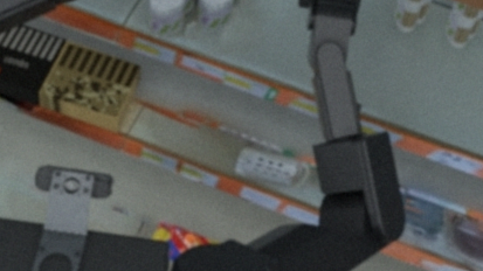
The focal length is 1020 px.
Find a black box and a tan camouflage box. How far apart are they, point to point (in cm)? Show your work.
Black box: pixel (32, 64), depth ≈ 209.2 cm
Tan camouflage box: pixel (74, 87), depth ≈ 207.0 cm
Difference in the image plane ≈ 10.1 cm
Depth difference = 209.2 - 207.0 = 2.2 cm
Distance = √(difference in the image plane² + depth difference²) = √(10.1² + 2.2²) = 10.3 cm
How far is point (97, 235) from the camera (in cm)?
127.3
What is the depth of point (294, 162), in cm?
205.7
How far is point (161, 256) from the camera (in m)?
1.266
